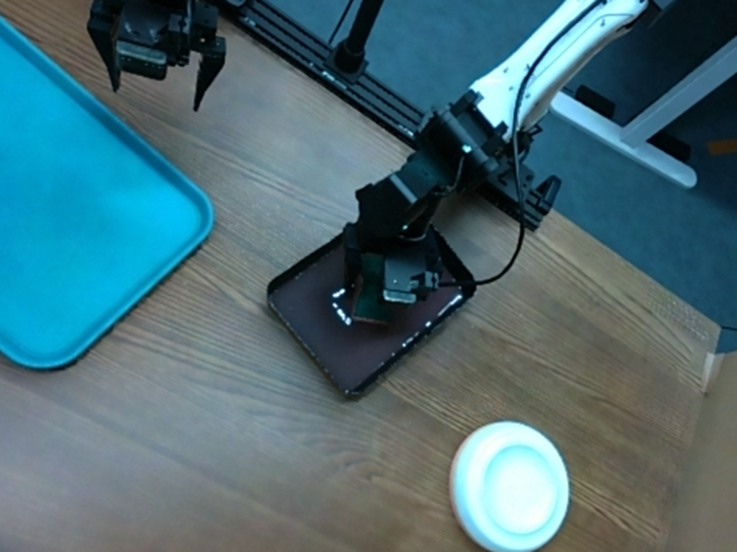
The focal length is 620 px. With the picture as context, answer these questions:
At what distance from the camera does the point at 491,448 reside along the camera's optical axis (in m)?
0.83

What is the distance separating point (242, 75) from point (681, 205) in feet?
5.99

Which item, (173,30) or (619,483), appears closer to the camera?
(173,30)

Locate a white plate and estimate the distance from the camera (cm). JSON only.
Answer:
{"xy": [505, 461], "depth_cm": 82.7}

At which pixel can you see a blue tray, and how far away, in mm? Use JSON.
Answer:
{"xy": [64, 185], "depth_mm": 810}

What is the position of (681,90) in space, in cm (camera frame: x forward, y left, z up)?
(190.2, -97.0, 56.8)

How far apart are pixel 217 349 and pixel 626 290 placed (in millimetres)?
685

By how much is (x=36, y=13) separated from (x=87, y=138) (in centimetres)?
18.6

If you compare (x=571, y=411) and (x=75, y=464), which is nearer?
(x=75, y=464)

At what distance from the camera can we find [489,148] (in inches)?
25.68

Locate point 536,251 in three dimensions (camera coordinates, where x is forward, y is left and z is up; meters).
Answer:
(1.009, -0.278, 0.038)

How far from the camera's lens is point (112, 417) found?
0.74 m

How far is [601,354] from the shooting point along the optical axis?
982 millimetres

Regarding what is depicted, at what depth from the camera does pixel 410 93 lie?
197.6 cm

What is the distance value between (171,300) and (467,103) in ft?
1.43

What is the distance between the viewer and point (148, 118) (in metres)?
0.88

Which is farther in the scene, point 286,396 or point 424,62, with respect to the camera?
point 424,62

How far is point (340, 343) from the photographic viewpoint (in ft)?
2.76

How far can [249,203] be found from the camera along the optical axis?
2.891ft
